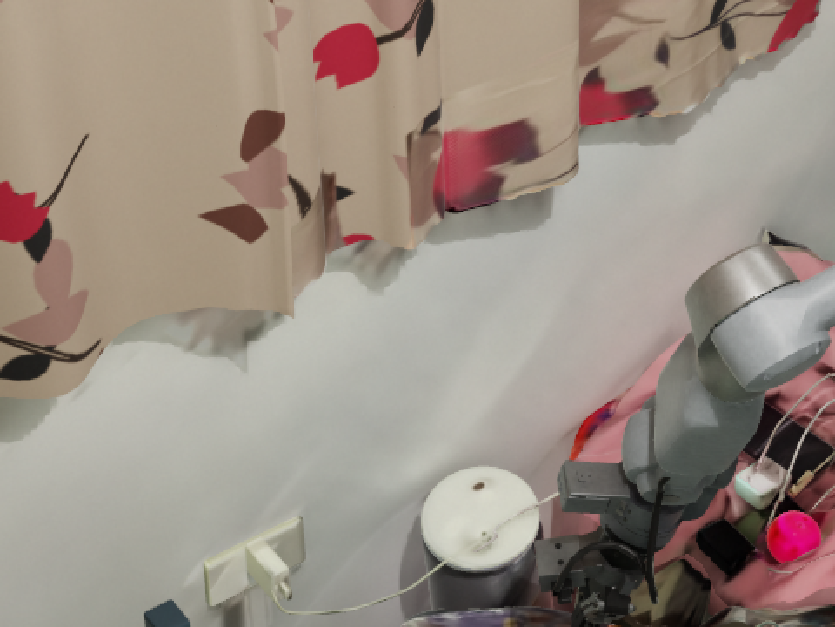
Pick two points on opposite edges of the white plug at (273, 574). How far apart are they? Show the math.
Real span ~ 7.2 cm
Edges: (247, 544), (292, 597)
Span in pixels = sqrt((292 - 247)**2 + (597 - 544)**2) = 70 px
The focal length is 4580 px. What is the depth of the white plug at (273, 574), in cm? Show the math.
Distance from the camera = focal length * real span / span in pixels = 4580 * 7.2 / 70 = 471.1 cm
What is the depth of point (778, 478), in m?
4.686
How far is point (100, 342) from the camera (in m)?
4.221
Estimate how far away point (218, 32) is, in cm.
401.1
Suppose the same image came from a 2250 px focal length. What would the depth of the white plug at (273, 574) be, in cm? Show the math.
Distance from the camera = focal length * real span / span in pixels = 2250 * 7.2 / 70 = 231.4 cm
